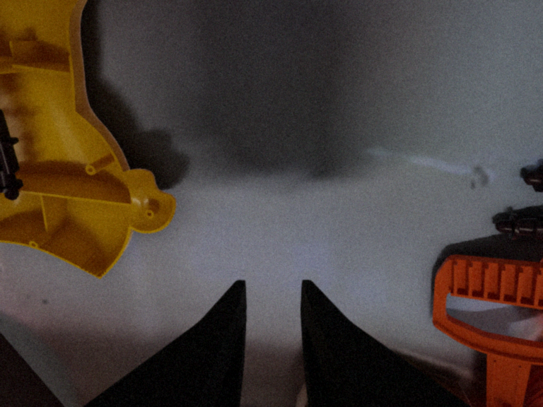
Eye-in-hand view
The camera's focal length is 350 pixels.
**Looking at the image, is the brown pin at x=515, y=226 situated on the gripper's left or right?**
right

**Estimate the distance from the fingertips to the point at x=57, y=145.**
around 132 mm

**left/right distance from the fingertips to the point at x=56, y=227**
left: 110 mm

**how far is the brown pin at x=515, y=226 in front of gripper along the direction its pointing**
around 39 mm

